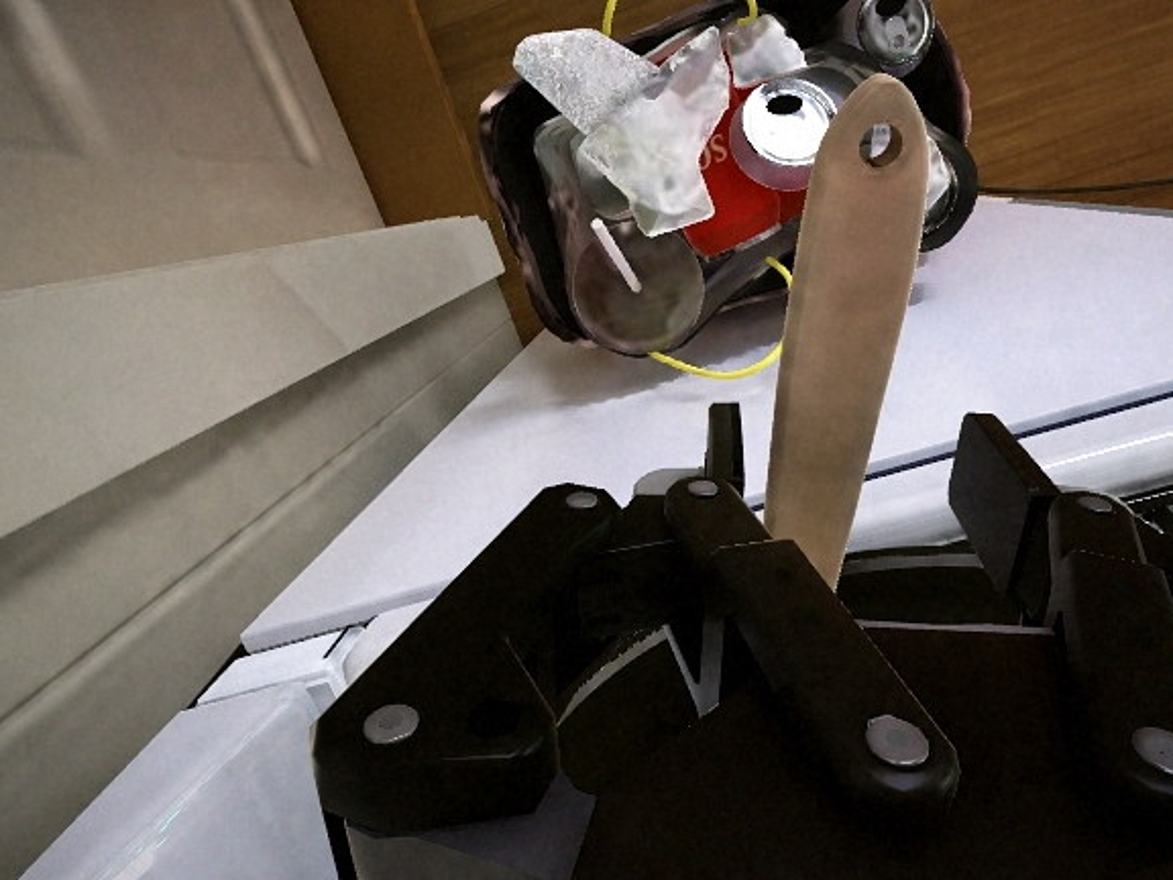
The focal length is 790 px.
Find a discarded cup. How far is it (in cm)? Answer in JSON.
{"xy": [636, 316], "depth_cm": 50.1}
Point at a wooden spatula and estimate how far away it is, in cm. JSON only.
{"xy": [838, 345], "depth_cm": 15.5}
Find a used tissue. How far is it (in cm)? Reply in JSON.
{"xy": [671, 131], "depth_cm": 41.6}
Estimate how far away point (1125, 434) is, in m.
0.276
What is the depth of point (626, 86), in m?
0.420
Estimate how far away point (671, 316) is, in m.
0.501
